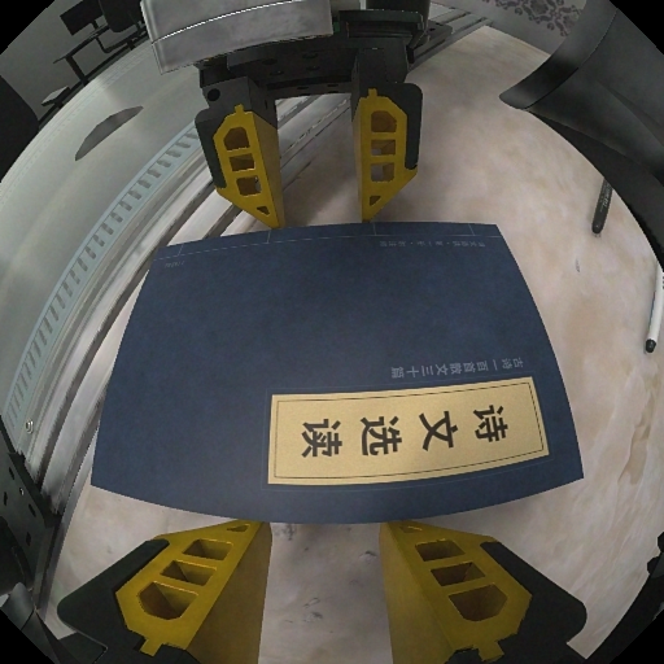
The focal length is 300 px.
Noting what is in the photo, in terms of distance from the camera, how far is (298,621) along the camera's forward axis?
99 millimetres

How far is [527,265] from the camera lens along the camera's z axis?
13.7 cm

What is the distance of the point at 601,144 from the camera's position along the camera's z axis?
10 mm

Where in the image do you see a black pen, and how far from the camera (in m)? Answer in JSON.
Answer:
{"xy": [607, 192], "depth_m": 0.137}

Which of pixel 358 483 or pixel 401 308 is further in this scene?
pixel 401 308

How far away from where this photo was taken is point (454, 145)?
0.161 meters

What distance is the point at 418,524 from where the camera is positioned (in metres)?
0.072

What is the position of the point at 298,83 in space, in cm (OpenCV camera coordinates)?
(-1.7, -12.7, 11.4)

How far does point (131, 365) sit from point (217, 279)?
0.174ft

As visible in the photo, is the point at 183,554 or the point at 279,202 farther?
the point at 279,202

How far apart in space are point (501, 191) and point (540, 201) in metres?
0.030

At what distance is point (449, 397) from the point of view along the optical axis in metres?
0.090

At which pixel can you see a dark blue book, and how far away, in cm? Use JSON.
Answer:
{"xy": [244, 357], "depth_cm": 10.3}

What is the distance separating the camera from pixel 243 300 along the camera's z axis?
116 mm

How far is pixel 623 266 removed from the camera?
13.3 cm

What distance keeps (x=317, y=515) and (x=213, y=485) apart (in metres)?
0.034

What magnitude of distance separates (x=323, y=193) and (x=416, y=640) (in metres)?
0.186

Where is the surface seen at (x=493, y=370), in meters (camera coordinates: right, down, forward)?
(0.056, 0.013, 0.093)
